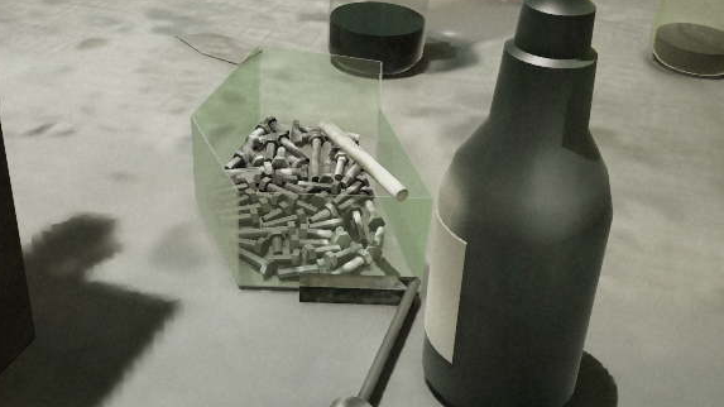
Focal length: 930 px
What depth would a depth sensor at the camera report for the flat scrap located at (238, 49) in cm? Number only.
72.3
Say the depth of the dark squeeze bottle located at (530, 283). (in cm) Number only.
35.8
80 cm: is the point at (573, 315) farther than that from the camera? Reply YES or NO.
NO
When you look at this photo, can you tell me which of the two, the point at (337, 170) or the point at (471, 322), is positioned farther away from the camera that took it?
point at (337, 170)
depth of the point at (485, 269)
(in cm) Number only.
36.0
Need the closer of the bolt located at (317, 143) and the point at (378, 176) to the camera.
point at (378, 176)
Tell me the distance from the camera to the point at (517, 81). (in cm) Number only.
33.7
